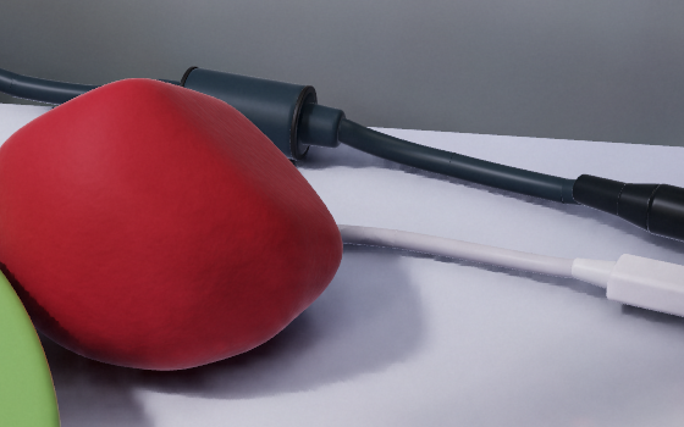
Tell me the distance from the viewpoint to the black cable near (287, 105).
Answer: 375 mm
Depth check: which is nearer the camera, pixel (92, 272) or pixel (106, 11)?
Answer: pixel (92, 272)
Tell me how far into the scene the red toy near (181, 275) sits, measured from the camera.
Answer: 283 mm
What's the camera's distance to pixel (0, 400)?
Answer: 258 mm
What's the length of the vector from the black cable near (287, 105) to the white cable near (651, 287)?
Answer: 89 mm
